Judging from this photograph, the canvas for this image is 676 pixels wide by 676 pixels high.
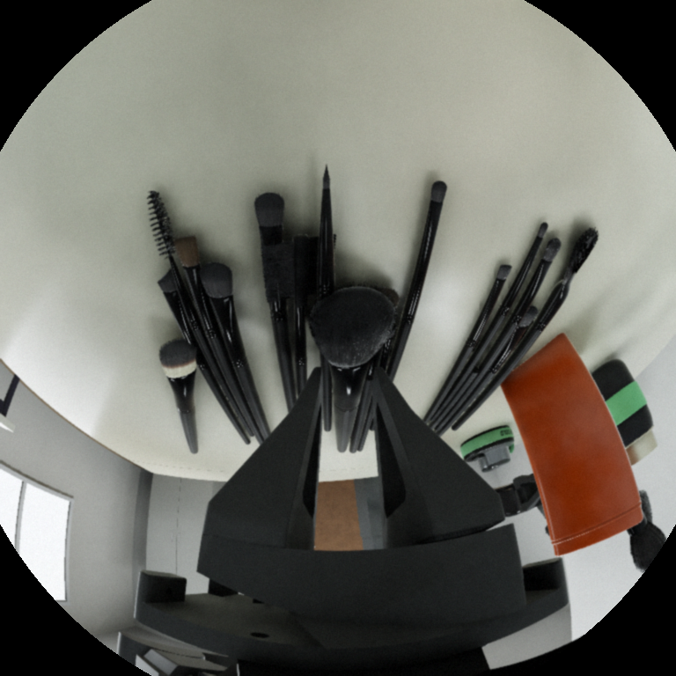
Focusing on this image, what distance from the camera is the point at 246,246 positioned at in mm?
84

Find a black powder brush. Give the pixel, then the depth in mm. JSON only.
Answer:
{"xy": [338, 329], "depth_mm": 90}

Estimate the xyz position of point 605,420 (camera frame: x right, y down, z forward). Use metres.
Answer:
(0.159, 0.049, 0.095)

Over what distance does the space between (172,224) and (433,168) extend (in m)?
0.087

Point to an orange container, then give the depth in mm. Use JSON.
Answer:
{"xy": [553, 403], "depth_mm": 131}

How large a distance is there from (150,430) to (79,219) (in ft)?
0.691

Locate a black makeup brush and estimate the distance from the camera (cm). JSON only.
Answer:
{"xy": [328, 276], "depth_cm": 8.7}

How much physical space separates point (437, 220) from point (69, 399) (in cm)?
31.1

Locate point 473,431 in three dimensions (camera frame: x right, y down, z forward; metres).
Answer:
(0.157, 0.109, 0.269)

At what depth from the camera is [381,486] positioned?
0.095 metres

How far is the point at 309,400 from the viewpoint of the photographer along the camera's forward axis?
0.088 m

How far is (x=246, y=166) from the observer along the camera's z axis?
0.063 meters

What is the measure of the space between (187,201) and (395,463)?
0.398 ft

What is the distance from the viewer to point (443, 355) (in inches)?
5.62

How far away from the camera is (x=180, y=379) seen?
120 millimetres

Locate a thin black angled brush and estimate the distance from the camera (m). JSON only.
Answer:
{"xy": [204, 369], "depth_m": 0.123}

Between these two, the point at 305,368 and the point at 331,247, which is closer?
the point at 331,247

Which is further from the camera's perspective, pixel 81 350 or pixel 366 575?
pixel 81 350

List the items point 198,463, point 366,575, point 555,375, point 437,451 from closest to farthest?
1. point 366,575
2. point 437,451
3. point 555,375
4. point 198,463

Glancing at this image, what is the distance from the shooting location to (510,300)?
0.106 m

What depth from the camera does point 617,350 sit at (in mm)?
184
